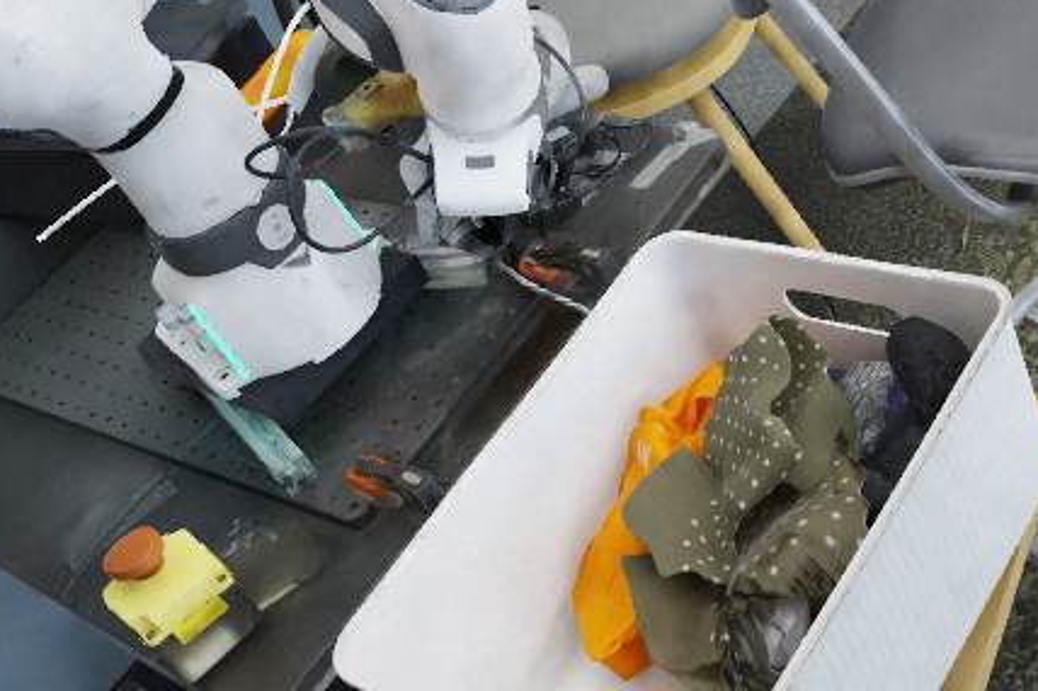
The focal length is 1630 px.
Q1. So how long's the emergency stop button?
A1. around 11.0 cm

Q2. gripper aperture needed for the emergency stop button?
A2. around 7.0 cm

Q3. Estimate the camera's range to the emergency stop button.
A3. around 110.2 cm

